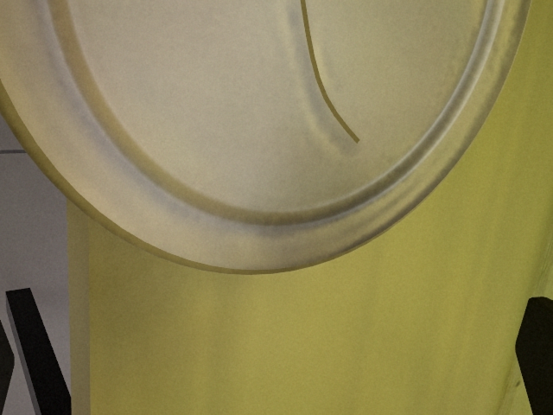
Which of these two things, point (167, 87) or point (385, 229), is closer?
point (167, 87)

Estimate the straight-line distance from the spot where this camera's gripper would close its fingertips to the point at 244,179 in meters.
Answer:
0.046

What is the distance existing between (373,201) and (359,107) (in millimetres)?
15

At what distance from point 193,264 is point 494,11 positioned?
2.26 inches

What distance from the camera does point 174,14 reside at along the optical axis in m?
0.061

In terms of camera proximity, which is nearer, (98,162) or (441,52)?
(98,162)

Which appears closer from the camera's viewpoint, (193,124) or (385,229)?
(193,124)

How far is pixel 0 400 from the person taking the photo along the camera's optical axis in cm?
10.6

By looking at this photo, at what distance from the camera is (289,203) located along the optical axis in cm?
7.7

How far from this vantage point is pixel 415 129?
0.278ft

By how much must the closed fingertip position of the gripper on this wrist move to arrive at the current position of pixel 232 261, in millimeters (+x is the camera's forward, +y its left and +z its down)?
(-35, 4, -16)

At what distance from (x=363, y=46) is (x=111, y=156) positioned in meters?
0.036

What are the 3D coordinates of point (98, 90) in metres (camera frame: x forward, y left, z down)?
(0.059, 0.019, -0.012)

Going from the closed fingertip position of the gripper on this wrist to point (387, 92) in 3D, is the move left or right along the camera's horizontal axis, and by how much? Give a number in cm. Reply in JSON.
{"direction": "right", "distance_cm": 1.8}

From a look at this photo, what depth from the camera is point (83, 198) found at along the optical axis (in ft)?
0.202

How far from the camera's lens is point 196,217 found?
6.9 cm

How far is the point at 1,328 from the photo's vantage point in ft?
0.350

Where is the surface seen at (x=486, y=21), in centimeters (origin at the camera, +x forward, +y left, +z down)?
(8.5, -3.1, -2.8)

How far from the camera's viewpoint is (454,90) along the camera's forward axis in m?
0.086

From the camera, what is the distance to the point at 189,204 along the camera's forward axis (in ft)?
0.225

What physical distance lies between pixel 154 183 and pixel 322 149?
2.4cm

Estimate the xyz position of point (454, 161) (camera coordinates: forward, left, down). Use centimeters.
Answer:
(9.0, -2.8, -0.7)
